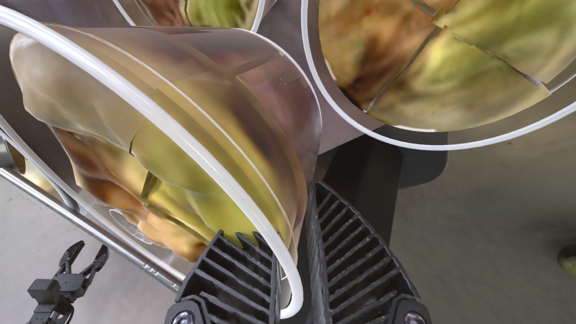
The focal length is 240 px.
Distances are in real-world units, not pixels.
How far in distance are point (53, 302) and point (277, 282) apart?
880 mm

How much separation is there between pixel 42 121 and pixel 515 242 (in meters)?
1.598

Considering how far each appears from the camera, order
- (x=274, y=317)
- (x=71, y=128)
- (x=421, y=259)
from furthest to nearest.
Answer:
(x=421, y=259)
(x=71, y=128)
(x=274, y=317)

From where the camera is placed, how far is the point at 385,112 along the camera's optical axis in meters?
0.158

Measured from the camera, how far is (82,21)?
0.348 metres

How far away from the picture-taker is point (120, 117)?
62 millimetres

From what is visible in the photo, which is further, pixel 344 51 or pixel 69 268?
pixel 69 268

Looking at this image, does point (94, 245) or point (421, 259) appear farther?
point (421, 259)

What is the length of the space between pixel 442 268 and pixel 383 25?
1746 millimetres

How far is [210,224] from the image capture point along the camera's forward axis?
78 mm

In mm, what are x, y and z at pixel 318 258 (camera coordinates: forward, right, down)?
(69, 9, 28)

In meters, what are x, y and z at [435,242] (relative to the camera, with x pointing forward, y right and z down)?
(1.331, 0.830, 0.451)

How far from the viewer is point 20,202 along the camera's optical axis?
2.652 ft

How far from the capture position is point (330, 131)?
28.2cm

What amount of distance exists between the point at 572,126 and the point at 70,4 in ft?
4.253

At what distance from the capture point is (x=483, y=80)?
12.7cm

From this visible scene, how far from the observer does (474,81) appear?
12.9 centimetres

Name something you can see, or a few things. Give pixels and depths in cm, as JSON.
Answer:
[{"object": "filled clear container", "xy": [567, 93], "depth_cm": 11.3}, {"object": "long steel ladle", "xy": [11, 157], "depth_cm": 45.1}]
